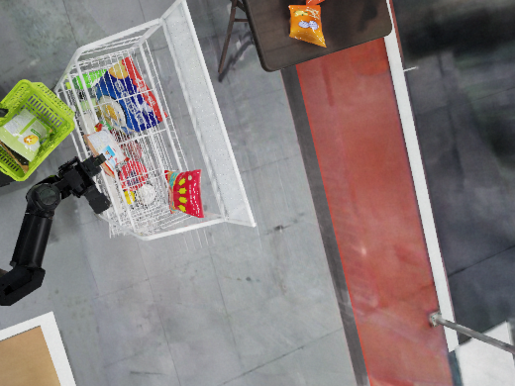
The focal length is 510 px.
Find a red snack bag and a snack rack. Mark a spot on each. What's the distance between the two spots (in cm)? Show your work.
Red snack bag: pixel (186, 184), depth ≈ 185.9 cm
Snack rack: pixel (198, 94), depth ≈ 157.3 cm
Offset in the image plane ≈ 27.6 cm
Depth offset = 185.9 - 157.3 = 28.6 cm
Total distance = sqrt(offset in the image plane^2 + depth offset^2) = sqrt(27.6^2 + 28.6^2) = 39.7 cm
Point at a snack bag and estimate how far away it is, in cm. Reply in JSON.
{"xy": [19, 160], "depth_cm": 201.0}
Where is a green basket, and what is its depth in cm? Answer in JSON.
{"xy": [43, 152], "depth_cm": 206.4}
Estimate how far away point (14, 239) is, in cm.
265.7
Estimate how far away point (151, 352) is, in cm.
296.1
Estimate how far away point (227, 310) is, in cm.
312.1
